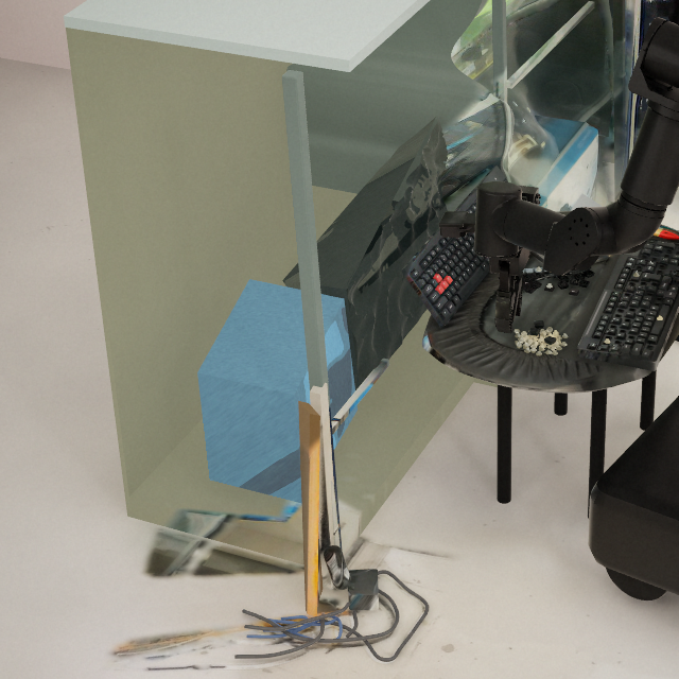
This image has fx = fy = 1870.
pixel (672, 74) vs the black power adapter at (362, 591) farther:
The black power adapter at (362, 591).
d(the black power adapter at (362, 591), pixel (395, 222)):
0.72 meters.
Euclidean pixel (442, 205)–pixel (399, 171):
0.15 meters.
